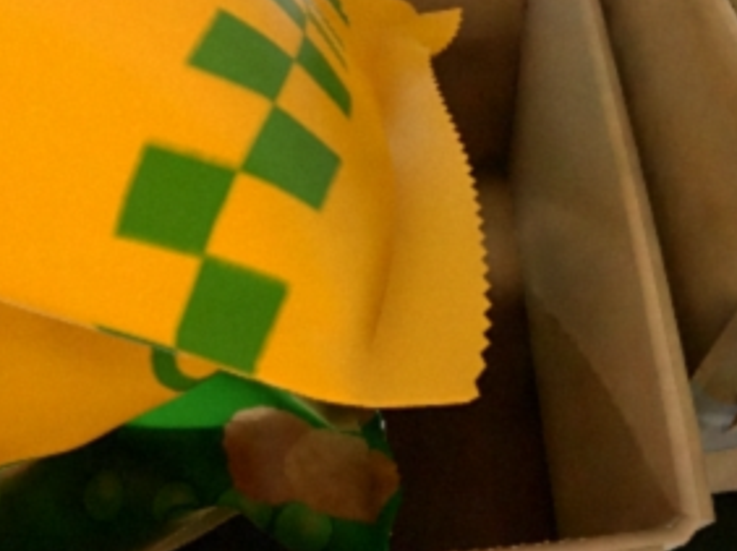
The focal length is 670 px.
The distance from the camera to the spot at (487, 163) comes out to 32.3 cm.
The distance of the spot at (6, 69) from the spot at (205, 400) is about 10.9 cm.
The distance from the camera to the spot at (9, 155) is 7.2 cm.
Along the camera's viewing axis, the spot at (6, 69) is 7.2 cm out.
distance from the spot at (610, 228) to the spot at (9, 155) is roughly 10.8 cm
